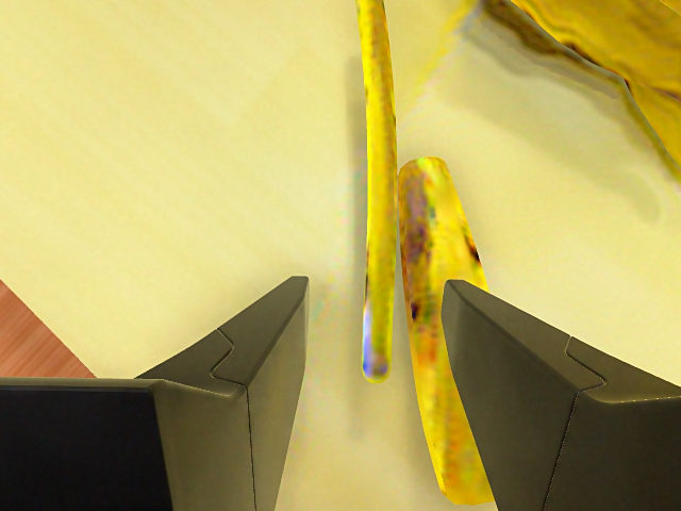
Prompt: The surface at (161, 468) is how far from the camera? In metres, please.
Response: 0.037 m.

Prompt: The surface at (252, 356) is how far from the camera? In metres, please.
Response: 0.065 m.

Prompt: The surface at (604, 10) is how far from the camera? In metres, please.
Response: 0.126 m.

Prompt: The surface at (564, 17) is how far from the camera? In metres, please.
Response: 0.126 m.

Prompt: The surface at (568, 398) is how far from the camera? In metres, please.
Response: 0.060 m.

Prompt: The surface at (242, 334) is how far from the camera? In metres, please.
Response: 0.072 m.

